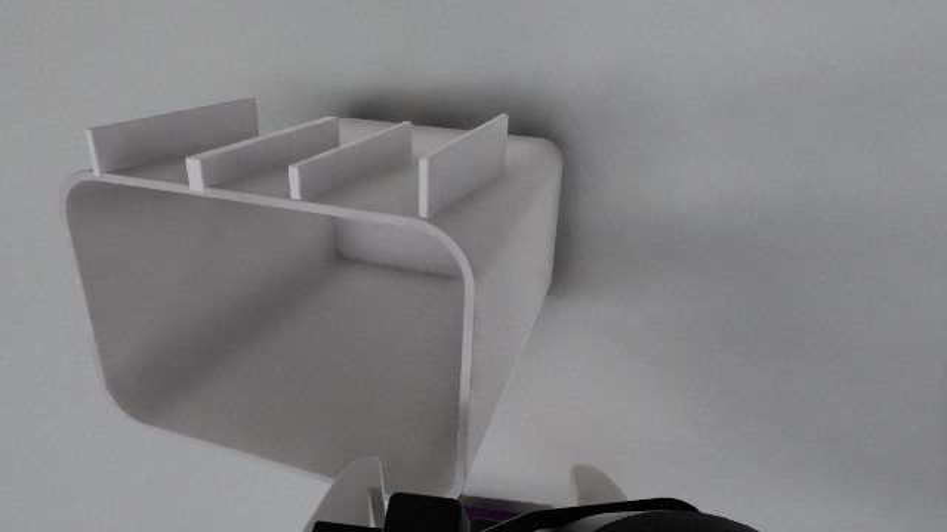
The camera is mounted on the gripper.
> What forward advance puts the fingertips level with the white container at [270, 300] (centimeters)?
8.9 cm
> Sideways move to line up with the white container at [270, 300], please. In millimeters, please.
67 mm left
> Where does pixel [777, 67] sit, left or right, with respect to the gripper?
Right
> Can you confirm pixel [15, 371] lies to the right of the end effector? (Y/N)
N
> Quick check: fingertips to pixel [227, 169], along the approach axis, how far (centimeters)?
4.0 cm
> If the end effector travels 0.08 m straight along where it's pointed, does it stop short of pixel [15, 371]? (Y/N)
Y
